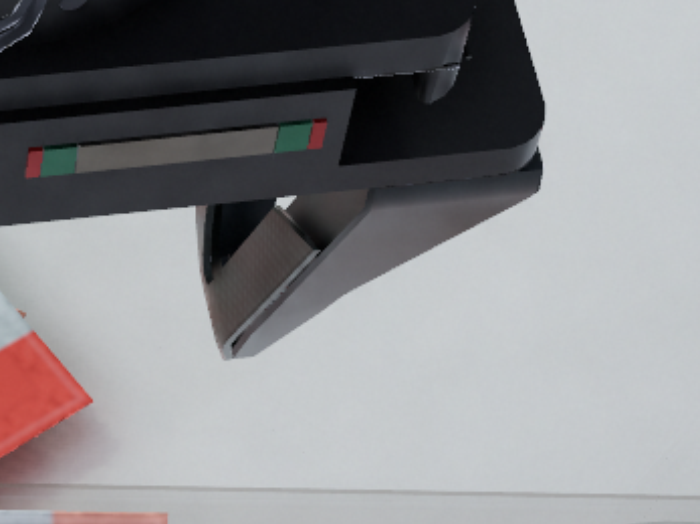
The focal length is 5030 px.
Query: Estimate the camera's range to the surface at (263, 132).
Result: Roughly 545 millimeters.
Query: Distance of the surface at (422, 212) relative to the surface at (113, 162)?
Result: 43 millimeters or so.
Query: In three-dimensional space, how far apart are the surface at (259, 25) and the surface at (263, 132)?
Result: Just about 13 millimeters.
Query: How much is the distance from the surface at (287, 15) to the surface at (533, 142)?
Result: The distance is about 37 millimeters.
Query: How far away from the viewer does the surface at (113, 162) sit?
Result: Looks like 543 millimeters.
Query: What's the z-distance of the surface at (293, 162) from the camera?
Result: That's 552 millimeters.
